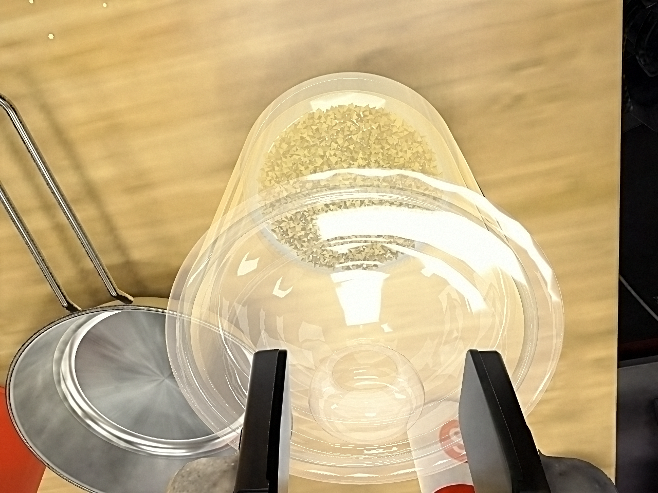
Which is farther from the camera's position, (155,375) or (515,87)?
(155,375)

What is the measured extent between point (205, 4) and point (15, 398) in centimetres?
17.9

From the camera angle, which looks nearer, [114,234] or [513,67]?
[513,67]

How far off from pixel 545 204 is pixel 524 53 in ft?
0.196

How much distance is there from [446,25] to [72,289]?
18.2cm

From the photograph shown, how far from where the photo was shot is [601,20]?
201 mm

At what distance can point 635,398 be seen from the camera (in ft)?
4.040

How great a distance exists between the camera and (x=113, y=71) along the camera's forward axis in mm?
211

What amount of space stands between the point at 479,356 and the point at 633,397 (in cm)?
127.6

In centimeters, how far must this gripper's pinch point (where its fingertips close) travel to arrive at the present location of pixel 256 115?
11.7

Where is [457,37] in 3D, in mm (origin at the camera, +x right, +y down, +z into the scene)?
(43, -70, 204)

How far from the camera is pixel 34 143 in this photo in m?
0.204

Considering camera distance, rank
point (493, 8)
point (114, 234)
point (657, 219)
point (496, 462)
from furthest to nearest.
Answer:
point (657, 219) > point (114, 234) > point (493, 8) > point (496, 462)

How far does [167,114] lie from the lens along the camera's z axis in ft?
0.719

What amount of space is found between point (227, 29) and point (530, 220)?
133 millimetres

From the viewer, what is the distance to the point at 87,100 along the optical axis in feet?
0.711

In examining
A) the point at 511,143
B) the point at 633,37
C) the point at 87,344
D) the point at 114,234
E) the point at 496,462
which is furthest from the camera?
the point at 633,37

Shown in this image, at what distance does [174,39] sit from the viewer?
8.10 inches

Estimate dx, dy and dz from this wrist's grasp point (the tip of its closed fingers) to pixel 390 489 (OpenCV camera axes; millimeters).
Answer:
(22, 99, 187)

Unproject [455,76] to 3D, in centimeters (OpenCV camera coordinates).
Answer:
(4.3, -5.8, 21.1)

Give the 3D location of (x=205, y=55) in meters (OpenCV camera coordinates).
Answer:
(-0.042, -0.065, 0.208)

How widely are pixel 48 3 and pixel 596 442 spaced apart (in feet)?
0.996

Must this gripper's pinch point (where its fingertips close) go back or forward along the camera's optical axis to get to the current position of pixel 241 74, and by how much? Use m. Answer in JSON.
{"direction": "forward", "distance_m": 0.074}

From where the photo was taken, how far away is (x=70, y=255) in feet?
0.821

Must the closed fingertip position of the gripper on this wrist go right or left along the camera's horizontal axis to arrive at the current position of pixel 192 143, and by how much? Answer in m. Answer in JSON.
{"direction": "left", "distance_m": 0.060}

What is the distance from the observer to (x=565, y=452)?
1.012 feet

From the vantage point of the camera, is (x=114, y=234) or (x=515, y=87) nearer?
(x=515, y=87)
